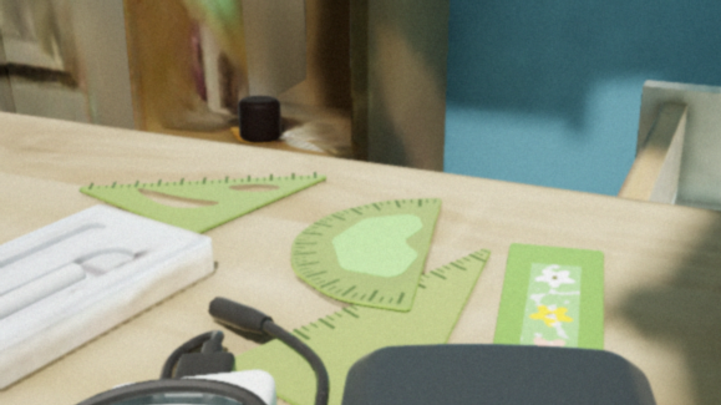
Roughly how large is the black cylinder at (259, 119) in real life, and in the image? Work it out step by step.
True span ≈ 8.1 cm
Opposite edges: (259, 96), (259, 143)
Span in the image = 143 − 96 = 47 px
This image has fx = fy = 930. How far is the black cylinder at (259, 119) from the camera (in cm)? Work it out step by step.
Distance = focal length × true span ÷ span in the image = 930 × 8.1 ÷ 47 = 160.3 cm
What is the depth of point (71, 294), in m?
0.287
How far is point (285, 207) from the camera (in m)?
0.382
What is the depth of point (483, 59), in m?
1.707
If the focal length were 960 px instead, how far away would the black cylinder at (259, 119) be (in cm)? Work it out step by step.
Distance = focal length × true span ÷ span in the image = 960 × 8.1 ÷ 47 = 165.4 cm
